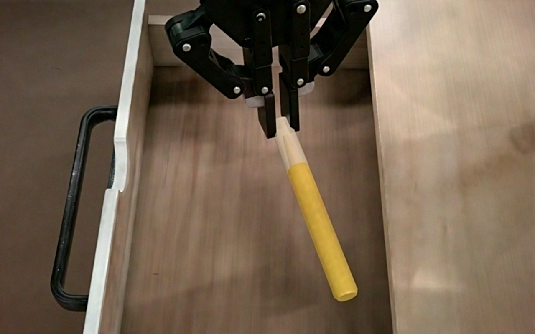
Q: How far should the jaws open to grab the yellow felt pen at column 316, row 206? Use a full sentence.
A: The yellow felt pen at column 316, row 206 is roughly 1.4 centimeters across.
